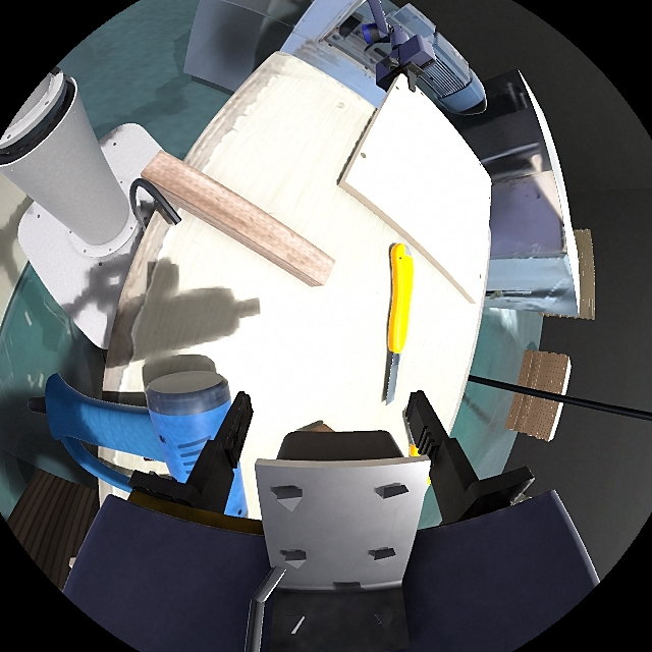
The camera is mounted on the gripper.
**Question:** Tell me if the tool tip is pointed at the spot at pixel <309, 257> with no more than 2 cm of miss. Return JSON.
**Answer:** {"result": false}

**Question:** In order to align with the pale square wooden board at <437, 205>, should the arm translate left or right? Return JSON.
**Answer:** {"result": "right"}

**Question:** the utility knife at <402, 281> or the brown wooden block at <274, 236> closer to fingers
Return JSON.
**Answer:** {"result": "brown wooden block"}

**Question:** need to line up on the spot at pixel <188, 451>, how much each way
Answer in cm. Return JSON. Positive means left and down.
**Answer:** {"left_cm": 10.8, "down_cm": 6.6}

